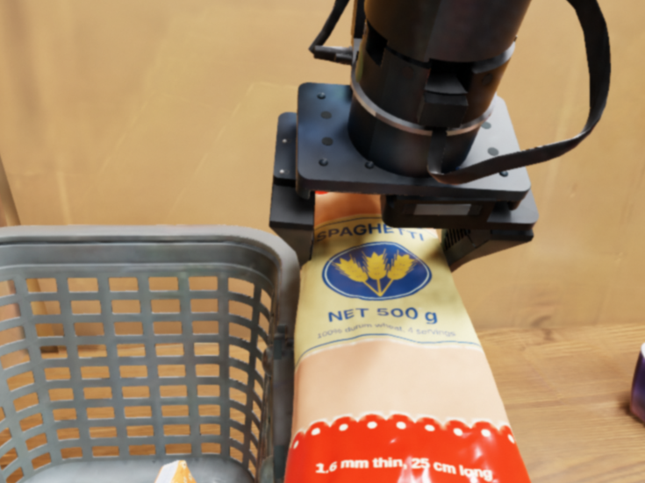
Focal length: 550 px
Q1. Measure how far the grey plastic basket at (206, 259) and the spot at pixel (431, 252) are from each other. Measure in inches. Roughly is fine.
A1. 9 in

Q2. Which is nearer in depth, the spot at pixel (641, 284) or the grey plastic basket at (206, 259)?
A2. The grey plastic basket at (206, 259)

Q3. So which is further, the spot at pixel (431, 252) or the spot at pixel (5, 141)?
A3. The spot at pixel (5, 141)

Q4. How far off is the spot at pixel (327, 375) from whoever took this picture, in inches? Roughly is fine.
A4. 9 in

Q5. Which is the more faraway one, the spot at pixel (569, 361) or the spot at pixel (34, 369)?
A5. The spot at pixel (569, 361)

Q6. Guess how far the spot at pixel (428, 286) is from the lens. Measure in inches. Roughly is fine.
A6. 11 in

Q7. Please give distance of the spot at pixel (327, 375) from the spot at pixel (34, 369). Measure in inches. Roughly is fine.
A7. 15 in

